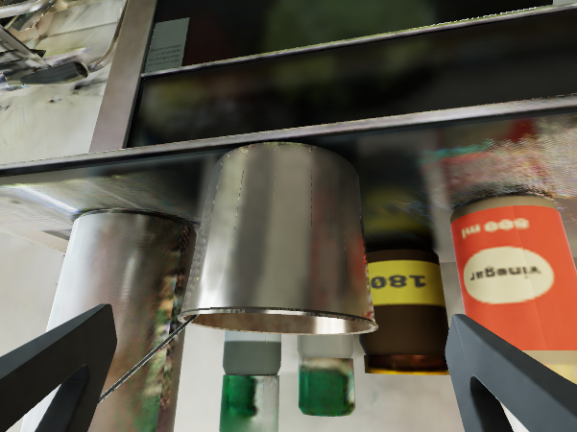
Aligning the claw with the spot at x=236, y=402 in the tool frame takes 1 inch left and 7 inches down.
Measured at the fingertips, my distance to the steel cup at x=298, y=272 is 1 inch.
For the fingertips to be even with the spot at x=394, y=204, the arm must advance 5 inches.
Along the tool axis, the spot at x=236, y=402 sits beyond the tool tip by 5 inches.
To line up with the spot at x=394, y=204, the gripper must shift right.
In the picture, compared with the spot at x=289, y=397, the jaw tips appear higher.
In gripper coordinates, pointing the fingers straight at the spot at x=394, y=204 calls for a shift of 2 inches right and 1 inch down.
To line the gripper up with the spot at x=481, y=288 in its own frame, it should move 4 inches right and 2 inches down.
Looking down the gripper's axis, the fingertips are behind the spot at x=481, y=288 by 3 inches.
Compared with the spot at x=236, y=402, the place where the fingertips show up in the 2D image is higher.
